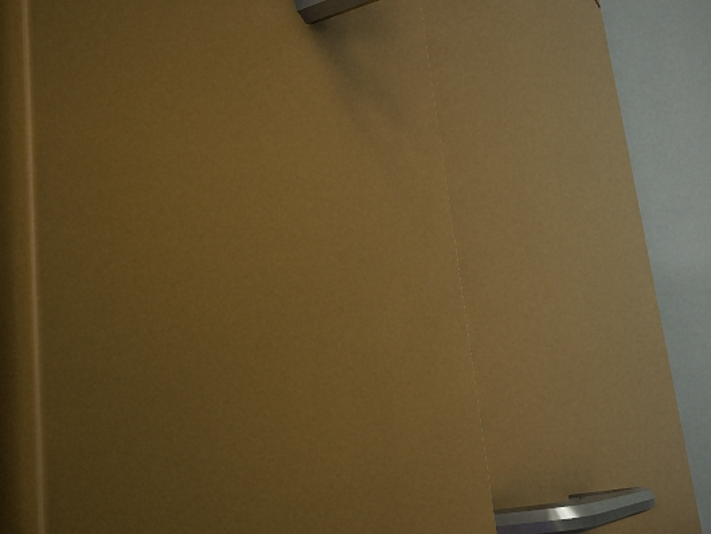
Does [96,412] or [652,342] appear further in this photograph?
[652,342]

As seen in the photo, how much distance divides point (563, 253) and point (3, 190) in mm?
409

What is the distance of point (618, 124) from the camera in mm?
780

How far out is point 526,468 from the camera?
366mm

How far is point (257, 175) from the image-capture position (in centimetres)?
17.2

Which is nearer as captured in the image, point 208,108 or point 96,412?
point 96,412

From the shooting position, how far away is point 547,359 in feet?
1.40

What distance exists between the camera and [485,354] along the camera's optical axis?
351mm

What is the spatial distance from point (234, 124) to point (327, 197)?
0.03 m

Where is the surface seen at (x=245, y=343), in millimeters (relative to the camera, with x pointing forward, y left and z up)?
(157, 18, -13)

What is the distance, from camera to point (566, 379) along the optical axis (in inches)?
17.71

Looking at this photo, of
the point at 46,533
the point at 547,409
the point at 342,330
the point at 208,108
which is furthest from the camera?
the point at 547,409

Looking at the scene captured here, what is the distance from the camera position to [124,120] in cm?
14.0

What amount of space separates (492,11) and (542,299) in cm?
14.8

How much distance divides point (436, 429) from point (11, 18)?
0.14 metres

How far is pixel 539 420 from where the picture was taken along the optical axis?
396 mm

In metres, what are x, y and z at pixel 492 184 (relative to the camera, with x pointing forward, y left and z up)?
(0.407, -0.059, 0.035)

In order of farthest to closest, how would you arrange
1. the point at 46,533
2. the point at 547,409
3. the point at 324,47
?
1. the point at 547,409
2. the point at 324,47
3. the point at 46,533

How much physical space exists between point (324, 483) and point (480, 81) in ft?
0.95

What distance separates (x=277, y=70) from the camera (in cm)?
18.8

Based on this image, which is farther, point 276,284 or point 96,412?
point 276,284

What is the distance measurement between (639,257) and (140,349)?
25.42 inches

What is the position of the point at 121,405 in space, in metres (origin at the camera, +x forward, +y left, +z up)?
(0.127, 0.031, -0.018)
